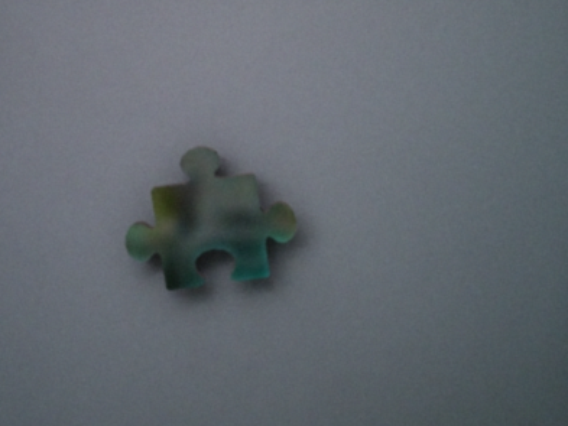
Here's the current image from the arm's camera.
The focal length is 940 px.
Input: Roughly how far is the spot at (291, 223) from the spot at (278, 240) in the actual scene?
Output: approximately 3mm
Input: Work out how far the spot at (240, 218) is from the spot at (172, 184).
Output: approximately 10mm
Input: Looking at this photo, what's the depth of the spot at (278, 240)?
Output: approximately 119mm
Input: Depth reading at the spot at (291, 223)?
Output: approximately 119mm
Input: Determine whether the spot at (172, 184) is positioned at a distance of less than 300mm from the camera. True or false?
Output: true
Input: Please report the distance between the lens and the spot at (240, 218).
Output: approximately 118mm
